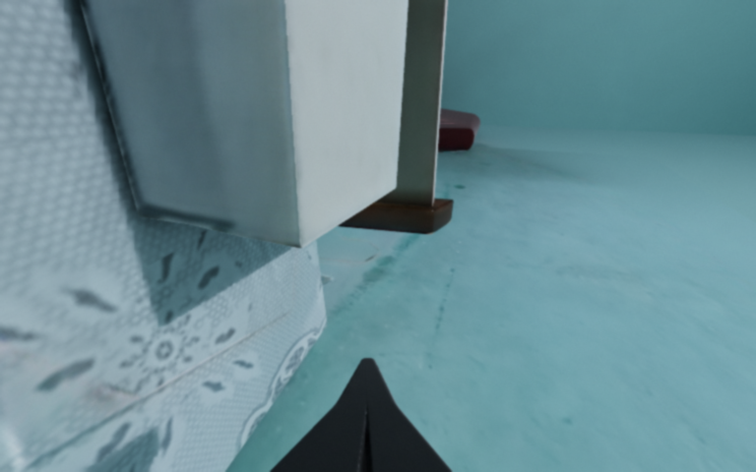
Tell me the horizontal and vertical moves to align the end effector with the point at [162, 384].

125 millimeters left and 58 millimeters down.

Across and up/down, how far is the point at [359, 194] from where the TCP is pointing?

6 millimeters left and 54 millimeters up.

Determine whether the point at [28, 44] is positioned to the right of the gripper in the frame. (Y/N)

N.

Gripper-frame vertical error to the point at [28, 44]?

114 millimeters up.

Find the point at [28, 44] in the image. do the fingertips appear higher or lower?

Lower.

